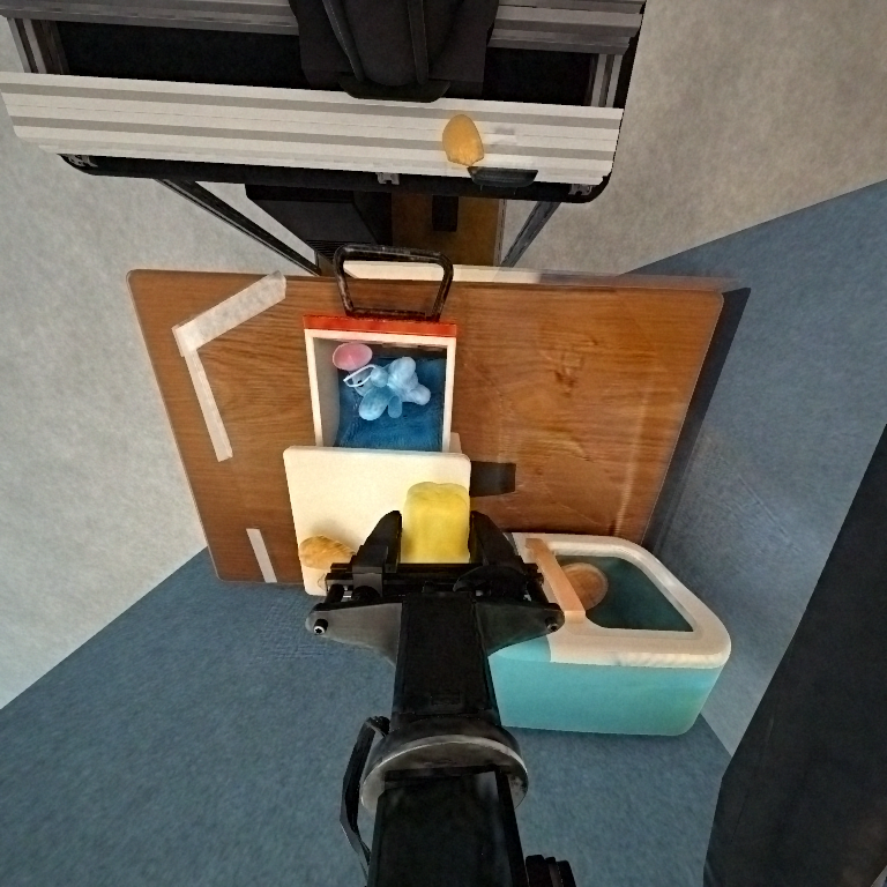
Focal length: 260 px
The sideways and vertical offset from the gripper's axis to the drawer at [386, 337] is 3.7 centimeters left and 10.9 centimeters up.
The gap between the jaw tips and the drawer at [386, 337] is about 13.2 centimeters.
